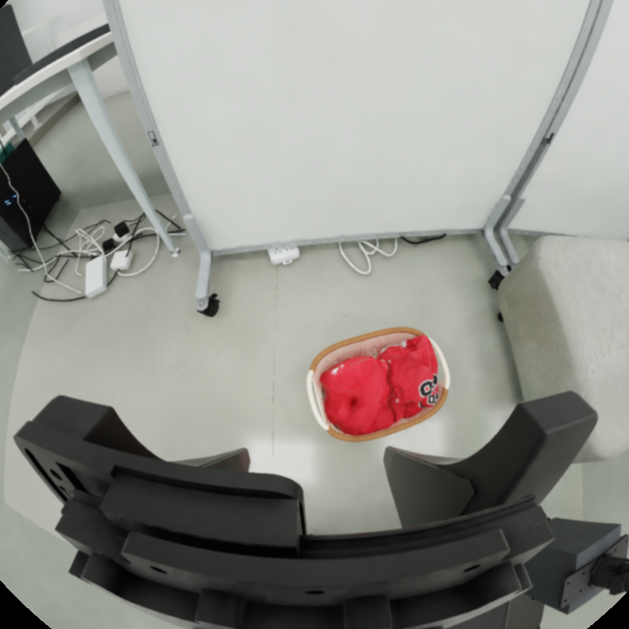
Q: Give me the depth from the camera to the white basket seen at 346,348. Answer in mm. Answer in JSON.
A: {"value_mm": 682}
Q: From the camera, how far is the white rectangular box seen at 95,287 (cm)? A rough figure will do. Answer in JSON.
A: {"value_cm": 86}
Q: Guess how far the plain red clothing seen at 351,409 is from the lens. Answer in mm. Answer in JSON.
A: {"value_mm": 649}
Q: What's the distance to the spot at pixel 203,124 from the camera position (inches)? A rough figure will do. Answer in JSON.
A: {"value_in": 19}
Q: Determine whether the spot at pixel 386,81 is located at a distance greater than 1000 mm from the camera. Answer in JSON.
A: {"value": false}
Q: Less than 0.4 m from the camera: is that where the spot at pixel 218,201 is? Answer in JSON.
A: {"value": false}
